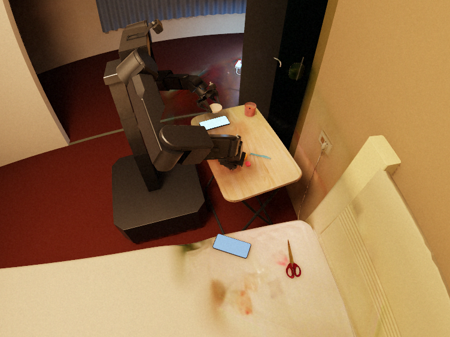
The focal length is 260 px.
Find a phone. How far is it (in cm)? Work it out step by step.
Pixel: (230, 244)
Opposite edges: (214, 240), (248, 251)
Size in pixels = √((248 − 214)² + (251 − 240)²) = 36 px
Physical size ≈ 15.7 cm
Depth = focal length × physical size ÷ size in pixels = 260 × 15.7 ÷ 36 = 113.4 cm
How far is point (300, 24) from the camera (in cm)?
110.5
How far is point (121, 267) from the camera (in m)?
1.00
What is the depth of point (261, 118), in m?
1.41
